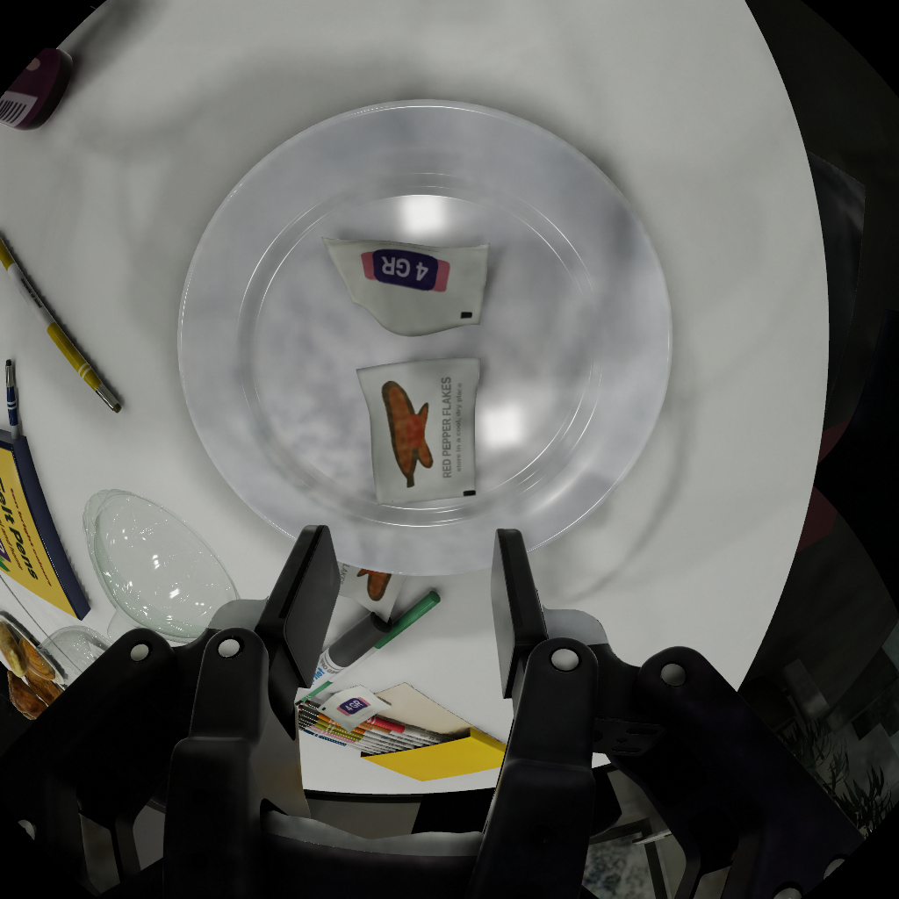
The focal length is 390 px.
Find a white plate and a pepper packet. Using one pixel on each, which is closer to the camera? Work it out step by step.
White plate: at (588, 292), depth ≈ 12.3 cm
Pepper packet: at (418, 463), depth ≈ 15.2 cm
Depths: 12.3 < 15.2
Answer: white plate
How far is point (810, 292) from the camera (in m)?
0.12
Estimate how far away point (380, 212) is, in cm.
11.4
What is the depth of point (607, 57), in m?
0.09
